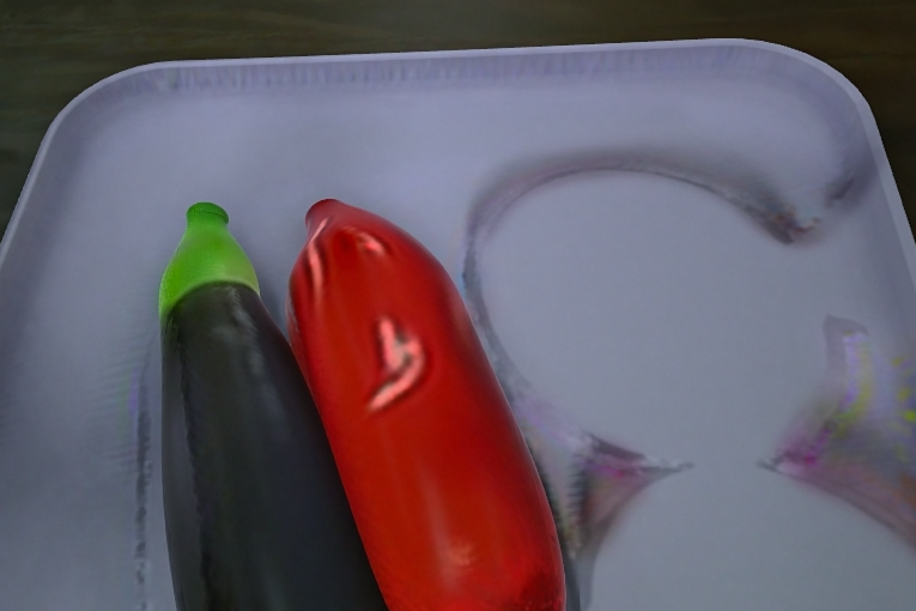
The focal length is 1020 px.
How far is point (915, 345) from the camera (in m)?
0.216
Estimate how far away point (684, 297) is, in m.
0.239
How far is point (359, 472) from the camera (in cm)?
19.0
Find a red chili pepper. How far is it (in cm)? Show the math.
Location: (381, 308)
Edges: (333, 451), (502, 390)
Size in pixels = √((502 − 333)² + (451 − 390)²) = 180 px
Physical size ≈ 3.6 cm
Distance = focal length × physical size ÷ size in pixels = 1020 × 3.6 ÷ 180 = 20.4 cm
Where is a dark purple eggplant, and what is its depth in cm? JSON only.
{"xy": [259, 509], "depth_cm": 18.3}
